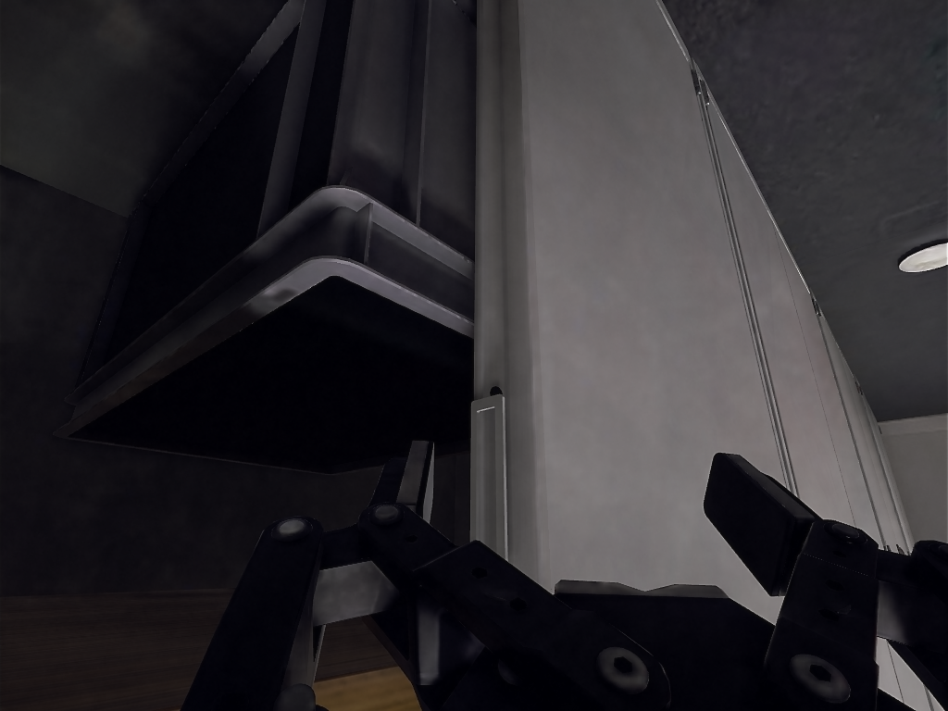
Input: lateral offset of pixel (x=607, y=567) from the gripper fingers?
Output: Laterally, pixel (x=607, y=567) lies away from the gripper tips by 4.8cm to the right.
Input: I'd like to know the vertical offset, gripper frame, from my fingers' line to pixel (x=72, y=638).
Output: To line the gripper up with pixel (x=72, y=638) in its own frame, it must move 14.4cm down.
Input: How far ahead of the fingertips is pixel (x=607, y=567), measured along the gripper's pointing direction?
Output: The approach-axis offset between the TCP and pixel (x=607, y=567) is 8.9cm.
Input: How far left/right must the TCP travel to sit in line with pixel (x=367, y=72)?
Output: The side offset from the fingertips to pixel (x=367, y=72) works out to 9.4cm to the left.
